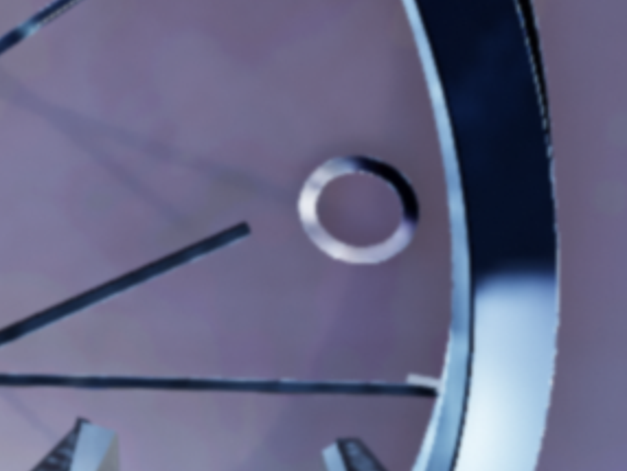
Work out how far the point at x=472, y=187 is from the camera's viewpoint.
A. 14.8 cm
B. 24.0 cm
A. 14.8 cm
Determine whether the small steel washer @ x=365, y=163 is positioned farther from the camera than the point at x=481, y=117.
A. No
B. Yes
B. Yes
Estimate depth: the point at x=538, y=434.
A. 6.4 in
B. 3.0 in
A. 6.4 in
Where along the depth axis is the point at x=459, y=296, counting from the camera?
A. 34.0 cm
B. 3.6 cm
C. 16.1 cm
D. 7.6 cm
C. 16.1 cm
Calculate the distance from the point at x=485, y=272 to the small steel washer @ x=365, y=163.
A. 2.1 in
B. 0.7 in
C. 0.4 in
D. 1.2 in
D. 1.2 in
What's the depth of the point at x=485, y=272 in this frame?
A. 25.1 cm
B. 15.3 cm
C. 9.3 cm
B. 15.3 cm
